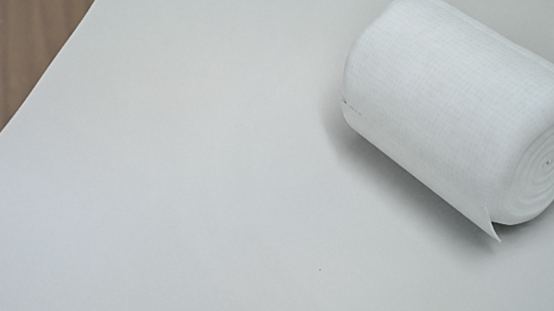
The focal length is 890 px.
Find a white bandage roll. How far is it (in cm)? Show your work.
Pixel: (406, 66)
Edge pixels: (412, 175), (515, 43)
Size in the image = sqrt((515 - 412)**2 + (175 - 43)**2) = 167 px
Real size ~ 3.5 cm
Depth = focal length * real size / size in the image = 890 * 3.5 / 167 = 18.7 cm
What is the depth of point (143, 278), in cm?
19.2
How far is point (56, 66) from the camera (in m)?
0.234
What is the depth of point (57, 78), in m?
0.232
